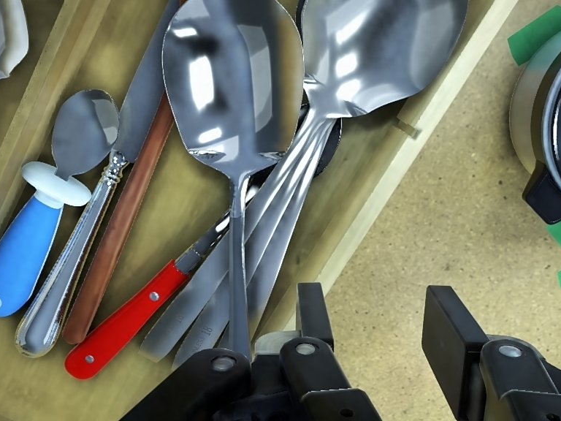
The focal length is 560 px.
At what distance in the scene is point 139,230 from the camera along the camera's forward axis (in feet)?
0.911

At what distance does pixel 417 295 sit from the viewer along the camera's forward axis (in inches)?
16.54

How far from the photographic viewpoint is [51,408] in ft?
1.008

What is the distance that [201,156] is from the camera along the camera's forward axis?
24.9 centimetres

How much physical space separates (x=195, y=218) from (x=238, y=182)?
0.139 feet

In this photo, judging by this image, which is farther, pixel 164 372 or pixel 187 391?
pixel 164 372

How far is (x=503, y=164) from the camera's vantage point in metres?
0.392

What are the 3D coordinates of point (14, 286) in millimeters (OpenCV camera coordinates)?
(-129, 37, 269)

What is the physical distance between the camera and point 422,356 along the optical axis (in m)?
0.434

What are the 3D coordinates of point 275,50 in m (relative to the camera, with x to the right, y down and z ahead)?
(-0.002, -0.068, 0.236)

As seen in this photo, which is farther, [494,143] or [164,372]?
[494,143]

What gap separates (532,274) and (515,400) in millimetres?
347

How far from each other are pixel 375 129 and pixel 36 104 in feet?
0.491

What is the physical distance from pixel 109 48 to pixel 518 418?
226 millimetres

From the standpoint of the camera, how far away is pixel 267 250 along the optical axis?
0.859ft

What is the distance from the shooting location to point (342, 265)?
24.5 cm

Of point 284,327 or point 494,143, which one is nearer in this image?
point 284,327
